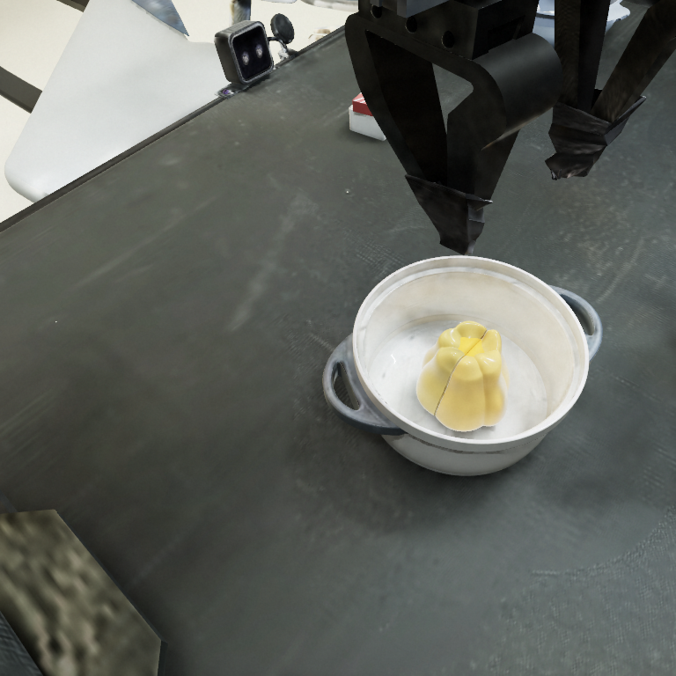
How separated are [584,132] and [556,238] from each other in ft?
0.68

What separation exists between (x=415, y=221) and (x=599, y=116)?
0.727 feet

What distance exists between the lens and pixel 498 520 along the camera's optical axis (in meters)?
0.27

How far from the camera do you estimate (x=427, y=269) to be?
1.002ft

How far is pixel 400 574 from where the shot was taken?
25.7 centimetres

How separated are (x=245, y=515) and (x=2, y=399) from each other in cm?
18.0

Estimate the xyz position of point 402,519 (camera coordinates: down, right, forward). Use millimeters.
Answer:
(94, 34, 273)

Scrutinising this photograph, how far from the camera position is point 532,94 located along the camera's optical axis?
114 millimetres

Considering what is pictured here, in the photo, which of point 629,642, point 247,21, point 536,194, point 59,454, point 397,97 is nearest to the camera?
point 397,97

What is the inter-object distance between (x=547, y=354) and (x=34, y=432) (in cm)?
30.6

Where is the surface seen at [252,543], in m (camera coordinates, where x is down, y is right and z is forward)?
(0.106, -0.044, 0.270)

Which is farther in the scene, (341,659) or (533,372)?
(533,372)

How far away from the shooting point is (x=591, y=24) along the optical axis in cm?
18.1

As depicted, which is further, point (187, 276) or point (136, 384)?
point (187, 276)

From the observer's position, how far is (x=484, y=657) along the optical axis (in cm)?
23.5

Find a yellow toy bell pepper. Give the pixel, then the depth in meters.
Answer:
(443, 366), 0.263 meters

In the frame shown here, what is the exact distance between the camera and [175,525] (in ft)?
0.91

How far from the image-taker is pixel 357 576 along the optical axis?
0.26 m
